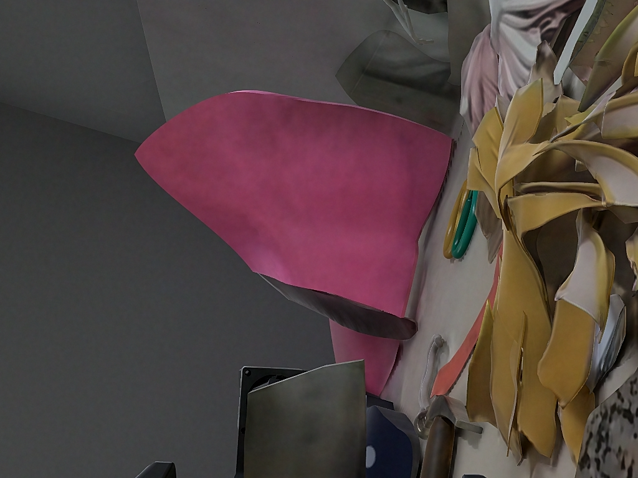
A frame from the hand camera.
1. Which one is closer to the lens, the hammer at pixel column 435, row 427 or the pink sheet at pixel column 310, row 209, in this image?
hammer
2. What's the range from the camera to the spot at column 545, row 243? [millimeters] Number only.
455
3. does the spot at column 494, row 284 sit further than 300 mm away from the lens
yes
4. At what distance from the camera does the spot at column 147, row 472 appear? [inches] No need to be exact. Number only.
4
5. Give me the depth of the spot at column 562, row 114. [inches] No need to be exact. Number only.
20
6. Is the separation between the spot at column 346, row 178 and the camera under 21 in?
no
